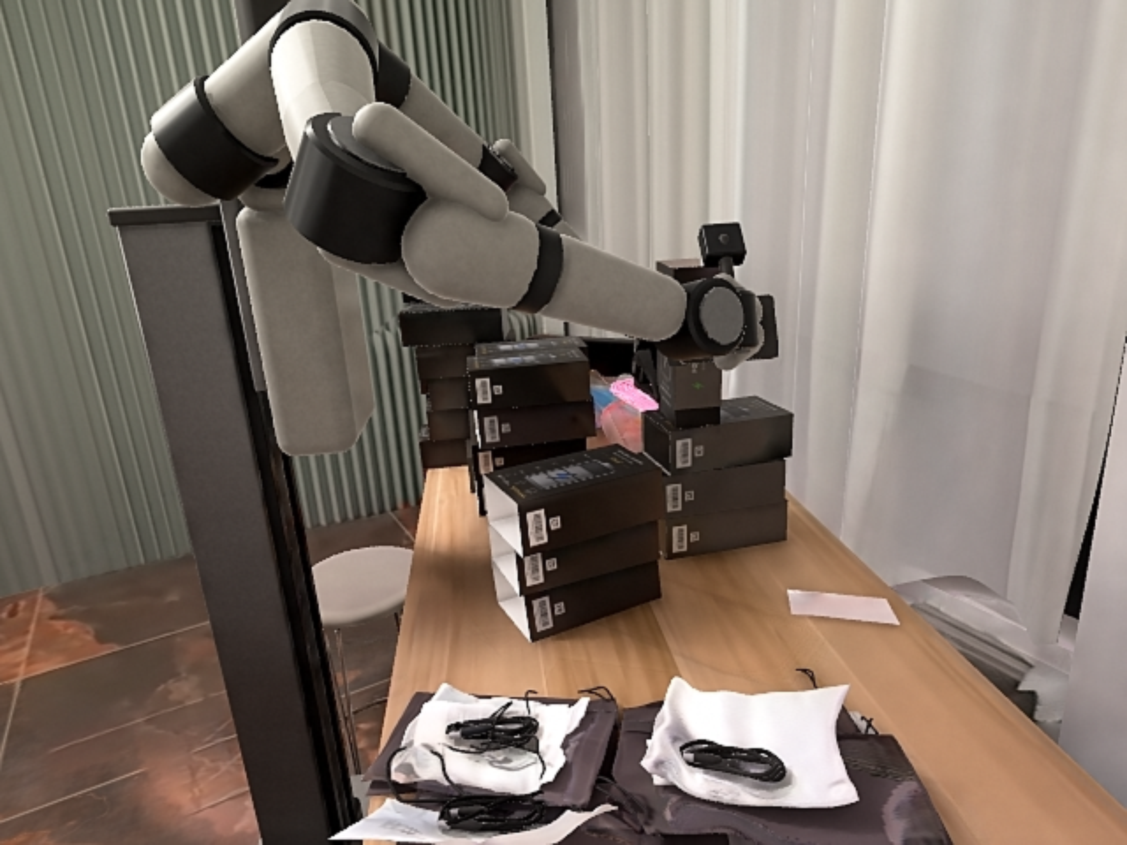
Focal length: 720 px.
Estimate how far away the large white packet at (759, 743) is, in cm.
55.1
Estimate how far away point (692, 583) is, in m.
0.93
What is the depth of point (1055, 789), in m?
0.59
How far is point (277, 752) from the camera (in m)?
1.01
